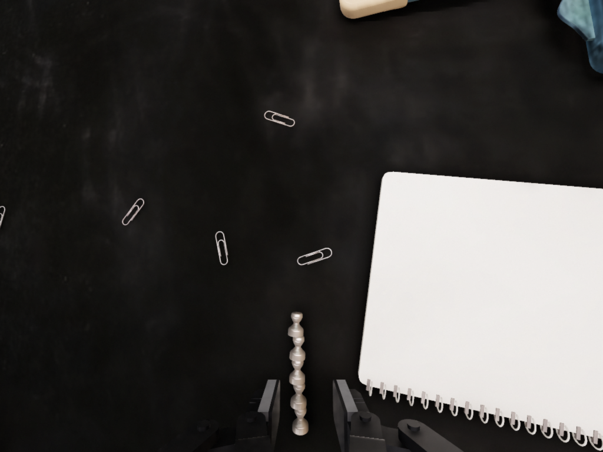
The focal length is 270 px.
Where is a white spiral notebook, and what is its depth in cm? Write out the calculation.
Position in the image: (502, 252)
Opposite edges: (479, 417), (499, 180)
Apparent span = sqrt((499 - 479)^2 + (417 - 180)^2) = 238 px
Physical span ≈ 14.9 cm
Depth = focal length * physical span / apparent span = 270 * 14.9 / 238 = 16.9 cm
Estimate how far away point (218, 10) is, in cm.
23.8
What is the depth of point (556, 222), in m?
0.172
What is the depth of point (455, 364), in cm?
17.2
